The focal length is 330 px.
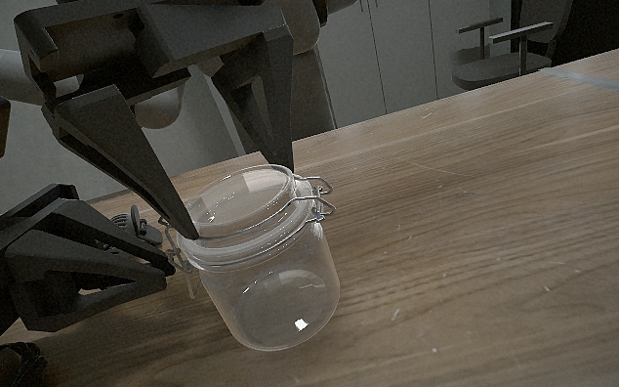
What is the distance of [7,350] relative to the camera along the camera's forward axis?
23.7 centimetres

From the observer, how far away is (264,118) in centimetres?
55.4

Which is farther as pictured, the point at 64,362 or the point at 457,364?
the point at 64,362

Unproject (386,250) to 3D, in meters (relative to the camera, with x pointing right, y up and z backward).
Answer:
(0.057, -0.042, -0.243)

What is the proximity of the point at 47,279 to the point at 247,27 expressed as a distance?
185 millimetres

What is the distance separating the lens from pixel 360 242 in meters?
0.258

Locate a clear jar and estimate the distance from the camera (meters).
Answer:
[246,259], 0.158 meters

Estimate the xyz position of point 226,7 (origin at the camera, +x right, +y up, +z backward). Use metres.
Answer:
(-0.038, 0.085, -0.149)

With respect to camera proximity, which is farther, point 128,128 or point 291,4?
point 291,4

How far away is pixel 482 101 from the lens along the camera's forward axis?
44.5cm

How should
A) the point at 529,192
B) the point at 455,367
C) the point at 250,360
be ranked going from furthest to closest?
1. the point at 529,192
2. the point at 250,360
3. the point at 455,367

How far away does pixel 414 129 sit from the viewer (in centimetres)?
42.5

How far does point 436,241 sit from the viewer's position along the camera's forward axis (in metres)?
0.236

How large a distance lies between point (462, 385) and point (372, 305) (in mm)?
64

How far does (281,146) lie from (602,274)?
0.191 meters

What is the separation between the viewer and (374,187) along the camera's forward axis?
327mm

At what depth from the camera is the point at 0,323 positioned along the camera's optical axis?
0.202m

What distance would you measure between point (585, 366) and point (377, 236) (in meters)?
0.140
